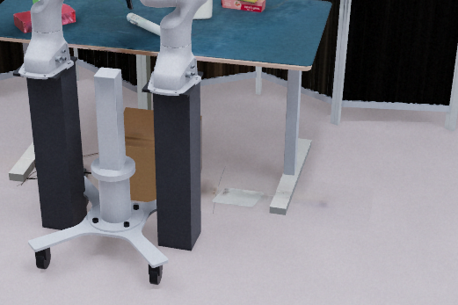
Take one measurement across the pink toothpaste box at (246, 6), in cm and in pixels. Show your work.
Actual size ≈ 19.3 cm
Endpoints: (221, 6), (265, 6)
Size in pixels = 265 - 221 = 44 px
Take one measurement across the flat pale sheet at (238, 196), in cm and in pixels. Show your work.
Actual size ≈ 17.8 cm
Endpoints: (218, 194), (258, 199)
Size in pixels = √((258 - 218)² + (199 - 194)²) = 40 px
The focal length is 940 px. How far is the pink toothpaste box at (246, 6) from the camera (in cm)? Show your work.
Depth = focal length · actual size / size in pixels = 940 · 19.3 / 44 = 412.3 cm
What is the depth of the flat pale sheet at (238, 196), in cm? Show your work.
Depth = focal length · actual size / size in pixels = 940 · 17.8 / 40 = 418.3 cm
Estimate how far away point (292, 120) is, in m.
4.056
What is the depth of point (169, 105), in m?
3.427
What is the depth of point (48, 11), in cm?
339.2
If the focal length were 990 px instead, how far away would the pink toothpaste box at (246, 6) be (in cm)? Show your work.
Depth = focal length · actual size / size in pixels = 990 · 19.3 / 44 = 434.2 cm
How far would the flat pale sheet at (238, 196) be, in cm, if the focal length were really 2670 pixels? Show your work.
Depth = focal length · actual size / size in pixels = 2670 · 17.8 / 40 = 1188.2 cm
